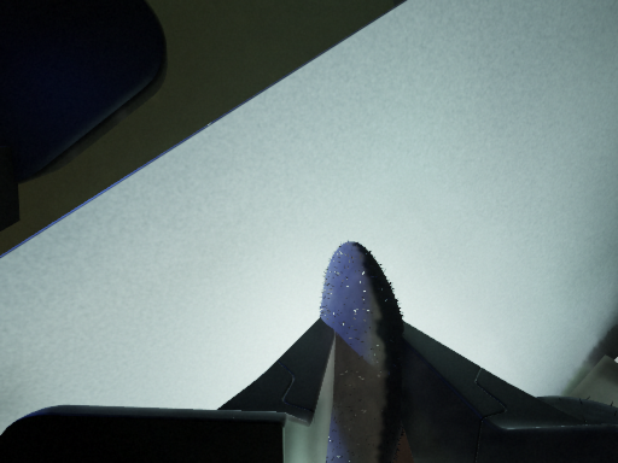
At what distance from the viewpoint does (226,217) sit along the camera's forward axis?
0.26m

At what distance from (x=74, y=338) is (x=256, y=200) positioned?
6.33 inches

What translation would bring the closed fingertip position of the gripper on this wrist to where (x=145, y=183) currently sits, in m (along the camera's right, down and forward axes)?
(-0.125, -0.064, 0.127)

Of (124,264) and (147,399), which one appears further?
(147,399)

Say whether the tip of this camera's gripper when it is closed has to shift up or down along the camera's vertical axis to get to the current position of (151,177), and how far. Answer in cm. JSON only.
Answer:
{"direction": "up", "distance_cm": 6.8}

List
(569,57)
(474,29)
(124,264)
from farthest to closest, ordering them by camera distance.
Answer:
(569,57)
(474,29)
(124,264)

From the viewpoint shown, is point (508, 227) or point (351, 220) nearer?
point (351, 220)

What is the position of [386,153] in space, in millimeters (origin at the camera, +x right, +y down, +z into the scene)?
(67, -67, 294)

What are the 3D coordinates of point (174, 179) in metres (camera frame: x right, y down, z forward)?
(-0.094, -0.036, 0.239)

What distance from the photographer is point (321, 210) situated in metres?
0.28

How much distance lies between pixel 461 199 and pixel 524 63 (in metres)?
0.14

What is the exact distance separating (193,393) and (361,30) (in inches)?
12.54

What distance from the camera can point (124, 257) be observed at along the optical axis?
0.788ft

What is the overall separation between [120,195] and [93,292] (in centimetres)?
7.1

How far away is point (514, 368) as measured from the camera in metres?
0.44

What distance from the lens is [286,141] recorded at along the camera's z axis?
260 mm

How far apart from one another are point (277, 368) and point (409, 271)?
289 mm

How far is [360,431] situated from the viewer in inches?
3.42

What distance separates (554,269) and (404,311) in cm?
21.7

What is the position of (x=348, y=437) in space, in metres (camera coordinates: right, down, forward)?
(0.010, 0.054, 0.089)

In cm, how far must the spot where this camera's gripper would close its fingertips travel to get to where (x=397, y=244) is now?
22.9

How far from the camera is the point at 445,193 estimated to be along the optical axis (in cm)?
32.8

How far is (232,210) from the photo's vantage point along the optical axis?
25.9 cm

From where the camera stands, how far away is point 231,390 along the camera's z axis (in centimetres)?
29.9

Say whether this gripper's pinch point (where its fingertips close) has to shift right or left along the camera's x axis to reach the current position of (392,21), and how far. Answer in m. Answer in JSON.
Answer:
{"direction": "right", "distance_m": 0.051}

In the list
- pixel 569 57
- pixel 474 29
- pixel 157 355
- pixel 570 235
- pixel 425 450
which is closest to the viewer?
pixel 425 450

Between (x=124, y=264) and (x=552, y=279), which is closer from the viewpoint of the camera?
(x=124, y=264)
